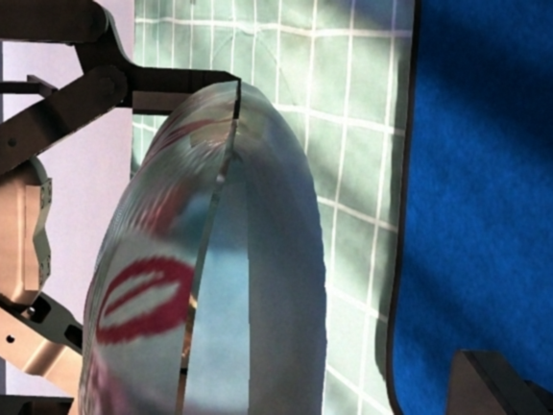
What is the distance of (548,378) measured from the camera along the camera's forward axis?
0.33 meters

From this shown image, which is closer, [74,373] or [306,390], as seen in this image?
[306,390]

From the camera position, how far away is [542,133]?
0.32 meters

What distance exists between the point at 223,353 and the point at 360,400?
0.35m

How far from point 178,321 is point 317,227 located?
0.128 ft

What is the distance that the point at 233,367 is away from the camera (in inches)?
4.59

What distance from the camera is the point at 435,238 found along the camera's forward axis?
0.38 metres

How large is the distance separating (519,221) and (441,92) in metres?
0.07

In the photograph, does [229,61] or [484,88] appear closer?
[484,88]

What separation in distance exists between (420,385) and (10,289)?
217 millimetres

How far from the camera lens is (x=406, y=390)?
1.329ft

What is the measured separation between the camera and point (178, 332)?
4.50 inches

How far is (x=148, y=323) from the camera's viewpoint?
0.389 ft

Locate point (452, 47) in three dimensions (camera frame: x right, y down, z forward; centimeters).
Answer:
(7.6, -6.9, 36.7)

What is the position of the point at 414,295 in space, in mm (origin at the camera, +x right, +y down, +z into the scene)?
(65, 41, 400)

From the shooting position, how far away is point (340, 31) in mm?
458

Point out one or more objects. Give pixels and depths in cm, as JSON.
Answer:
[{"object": "silver packet", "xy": [259, 305], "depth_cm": 11.8}]

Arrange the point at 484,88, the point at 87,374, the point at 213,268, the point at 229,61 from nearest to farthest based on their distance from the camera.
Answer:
the point at 213,268, the point at 87,374, the point at 484,88, the point at 229,61
